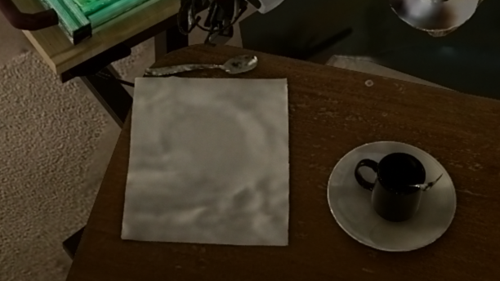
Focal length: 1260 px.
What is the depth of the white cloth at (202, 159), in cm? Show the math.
Actual size ≈ 27.8 cm
Endpoints: (129, 158), (288, 162)
Size in the image = √((288 - 129)² + (162 - 158)²) = 159 px
Distance from the camera = focal length · actual size / size in the image = 1260 · 27.8 / 159 = 220.3 cm
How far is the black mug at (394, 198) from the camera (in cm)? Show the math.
Actual size ≈ 11.8 cm
Endpoints: (386, 156), (400, 222)
Size in the image = √((400 - 386)² + (222 - 156)²) = 67 px
Distance from the camera = focal length · actual size / size in the image = 1260 · 11.8 / 67 = 221.9 cm
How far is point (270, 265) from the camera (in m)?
2.10
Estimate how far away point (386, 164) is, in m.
2.13
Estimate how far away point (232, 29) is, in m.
2.17
